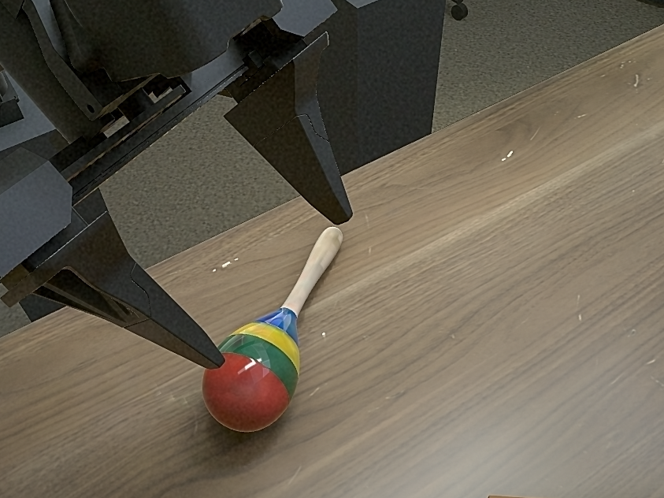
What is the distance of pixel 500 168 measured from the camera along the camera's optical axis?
602mm

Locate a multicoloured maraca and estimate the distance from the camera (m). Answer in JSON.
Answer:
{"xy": [246, 403], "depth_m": 0.402}

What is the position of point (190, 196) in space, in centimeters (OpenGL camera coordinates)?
(-39.7, 14.7, -182.8)

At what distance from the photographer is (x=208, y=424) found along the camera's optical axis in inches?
17.60

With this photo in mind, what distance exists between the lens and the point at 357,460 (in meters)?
0.429

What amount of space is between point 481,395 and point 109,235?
12.71 inches

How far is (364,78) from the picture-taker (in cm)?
87.6

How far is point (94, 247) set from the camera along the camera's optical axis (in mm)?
200

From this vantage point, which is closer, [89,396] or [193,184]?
[89,396]

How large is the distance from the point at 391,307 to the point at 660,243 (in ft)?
0.726

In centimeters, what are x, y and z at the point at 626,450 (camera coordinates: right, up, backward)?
(18.4, -12.6, -43.2)

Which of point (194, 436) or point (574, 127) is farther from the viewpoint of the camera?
point (574, 127)

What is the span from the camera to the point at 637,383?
46.2cm

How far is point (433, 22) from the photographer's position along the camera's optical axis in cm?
88.3

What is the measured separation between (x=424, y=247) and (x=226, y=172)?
1414 mm

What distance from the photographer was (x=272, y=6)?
197 mm

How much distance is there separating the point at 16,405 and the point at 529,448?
1.150 feet

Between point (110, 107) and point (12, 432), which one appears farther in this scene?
point (12, 432)
